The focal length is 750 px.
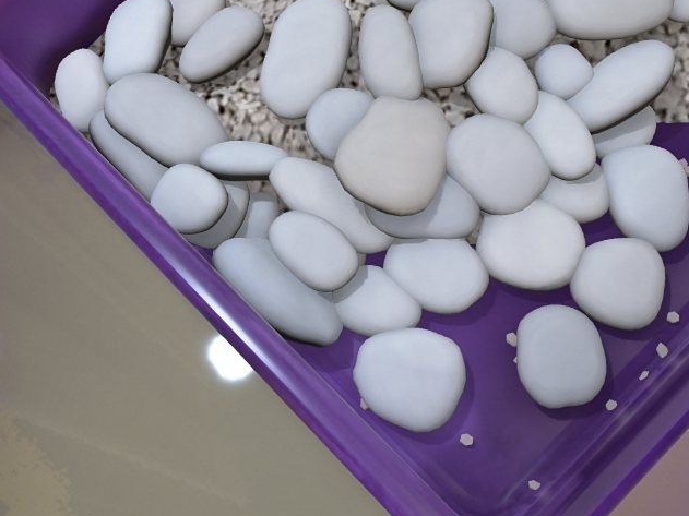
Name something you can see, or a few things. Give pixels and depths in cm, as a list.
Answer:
- pebble (548,242): 21.9 cm

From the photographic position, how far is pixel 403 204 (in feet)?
0.697

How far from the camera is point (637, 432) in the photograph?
0.160 metres

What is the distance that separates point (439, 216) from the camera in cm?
22.1

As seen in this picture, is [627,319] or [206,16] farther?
[206,16]

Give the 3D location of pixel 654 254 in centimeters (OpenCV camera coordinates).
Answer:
(9.0, -0.1, 21.6)

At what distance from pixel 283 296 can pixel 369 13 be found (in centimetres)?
9.4

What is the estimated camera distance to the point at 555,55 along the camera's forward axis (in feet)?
0.762

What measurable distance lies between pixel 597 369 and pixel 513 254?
4.0 centimetres

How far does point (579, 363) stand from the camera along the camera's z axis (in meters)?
0.204

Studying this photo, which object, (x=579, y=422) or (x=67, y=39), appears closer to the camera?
(x=579, y=422)

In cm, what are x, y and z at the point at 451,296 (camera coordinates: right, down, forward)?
(3.1, 1.1, 21.7)

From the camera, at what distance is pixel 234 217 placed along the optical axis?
231 mm

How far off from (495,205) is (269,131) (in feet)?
0.246

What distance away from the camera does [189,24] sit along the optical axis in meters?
0.250

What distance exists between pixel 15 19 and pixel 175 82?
0.053 m

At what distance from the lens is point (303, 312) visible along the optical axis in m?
0.211

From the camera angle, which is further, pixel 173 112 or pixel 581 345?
pixel 173 112
